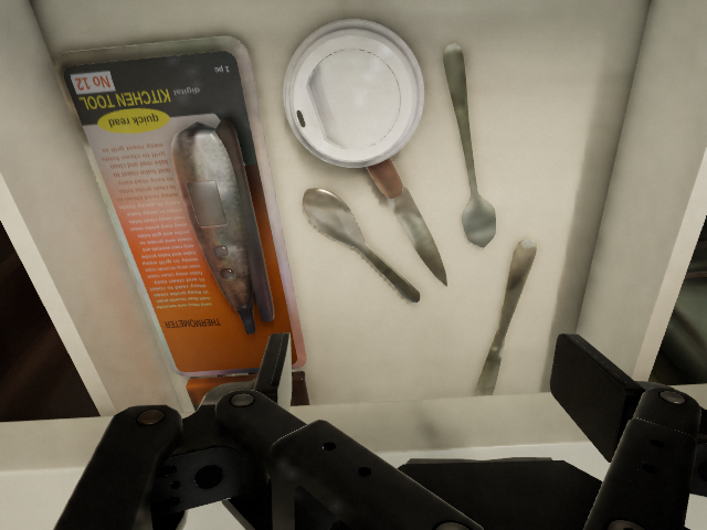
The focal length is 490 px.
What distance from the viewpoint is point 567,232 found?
15.19 inches

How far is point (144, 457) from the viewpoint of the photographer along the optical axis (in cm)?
9.0

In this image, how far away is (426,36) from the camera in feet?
1.01

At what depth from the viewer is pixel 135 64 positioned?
1.021 feet

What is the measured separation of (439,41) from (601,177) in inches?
6.24

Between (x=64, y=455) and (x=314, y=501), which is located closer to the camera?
(x=314, y=501)

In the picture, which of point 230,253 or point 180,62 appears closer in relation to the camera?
point 180,62

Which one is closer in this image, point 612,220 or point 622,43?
point 622,43

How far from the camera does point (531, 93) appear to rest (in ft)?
1.08

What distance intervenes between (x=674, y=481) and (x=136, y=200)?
36.2 cm

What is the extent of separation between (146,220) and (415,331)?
0.24 metres

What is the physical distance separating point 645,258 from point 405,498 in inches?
12.26

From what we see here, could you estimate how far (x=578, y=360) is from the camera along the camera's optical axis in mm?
145

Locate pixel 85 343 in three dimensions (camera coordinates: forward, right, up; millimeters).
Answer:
(333, -182, -54)

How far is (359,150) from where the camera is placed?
1.048 feet

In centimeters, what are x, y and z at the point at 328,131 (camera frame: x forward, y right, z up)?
(32.1, -1.6, 8.7)

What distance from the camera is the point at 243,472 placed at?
0.355 ft
